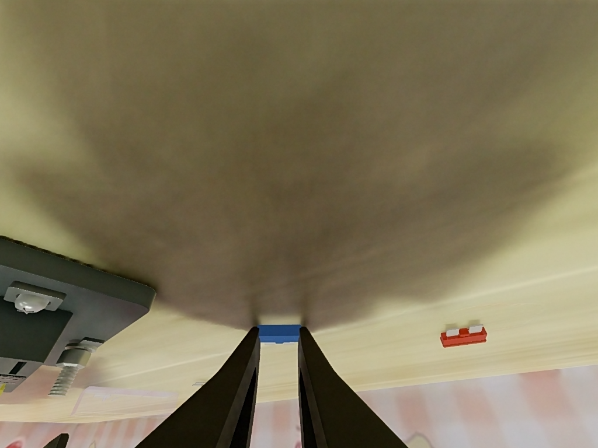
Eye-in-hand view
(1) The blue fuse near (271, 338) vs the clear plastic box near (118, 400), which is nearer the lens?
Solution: blue fuse
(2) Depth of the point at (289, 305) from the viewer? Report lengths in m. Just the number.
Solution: 0.086
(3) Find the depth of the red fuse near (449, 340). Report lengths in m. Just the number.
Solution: 0.109
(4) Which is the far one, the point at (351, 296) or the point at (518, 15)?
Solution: point at (351, 296)
